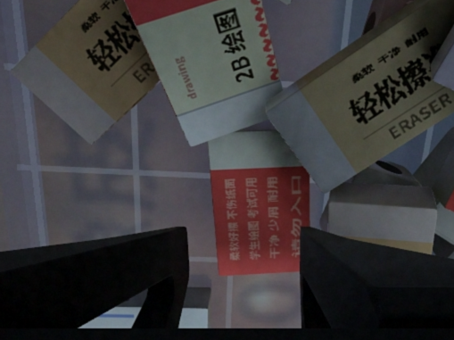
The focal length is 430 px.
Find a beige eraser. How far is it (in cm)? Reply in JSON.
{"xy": [325, 114], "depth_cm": 9.9}
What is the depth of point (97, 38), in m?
0.103
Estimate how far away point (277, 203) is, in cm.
11.8
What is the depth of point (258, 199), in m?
0.117
